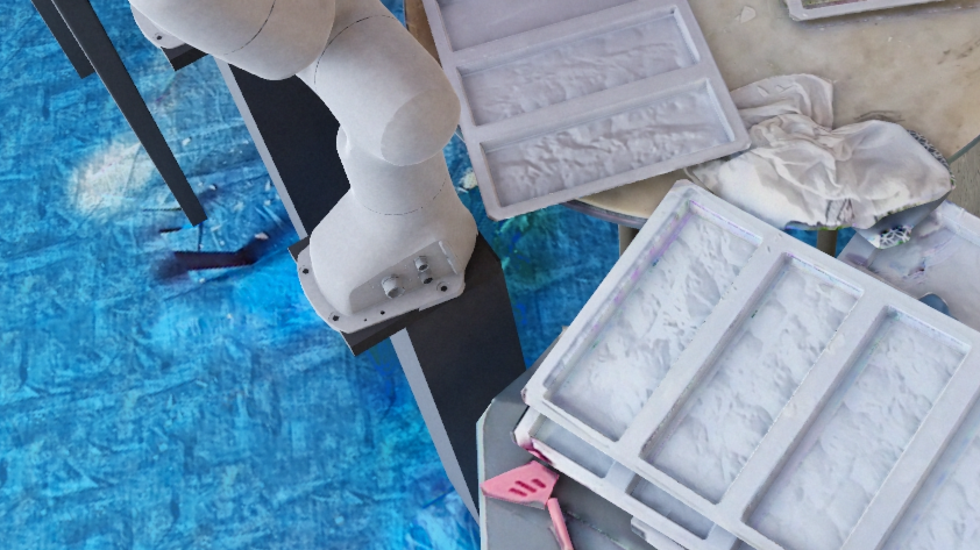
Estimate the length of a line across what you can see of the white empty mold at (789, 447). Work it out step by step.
Physical size ≈ 33.8 cm
Opposite edges: (734, 534), (891, 287)
Size in pixels = √((891 − 734)² + (534 − 287)²) = 293 px
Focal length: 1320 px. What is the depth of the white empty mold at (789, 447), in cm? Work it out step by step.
Distance = focal length × physical size / size in pixels = 1320 × 33.8 / 293 = 152.3 cm
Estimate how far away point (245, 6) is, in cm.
110.7
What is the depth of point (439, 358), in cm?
170.9
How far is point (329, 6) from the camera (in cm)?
119.2
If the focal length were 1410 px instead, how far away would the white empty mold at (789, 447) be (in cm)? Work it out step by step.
Distance = focal length × physical size / size in pixels = 1410 × 33.8 / 293 = 162.7 cm
